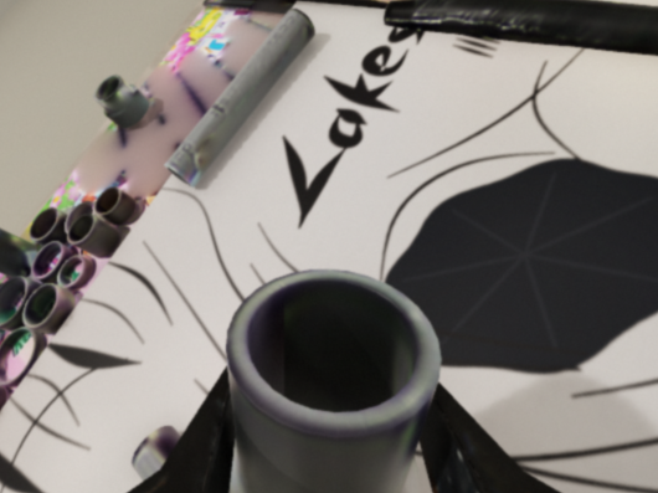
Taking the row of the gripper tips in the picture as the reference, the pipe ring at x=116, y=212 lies above it.
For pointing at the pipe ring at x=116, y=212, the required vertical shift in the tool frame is down.
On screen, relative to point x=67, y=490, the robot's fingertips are higher.
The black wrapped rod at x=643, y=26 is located 0.197 metres from the end effector's fingertips.
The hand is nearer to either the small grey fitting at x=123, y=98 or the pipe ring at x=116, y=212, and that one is the pipe ring.
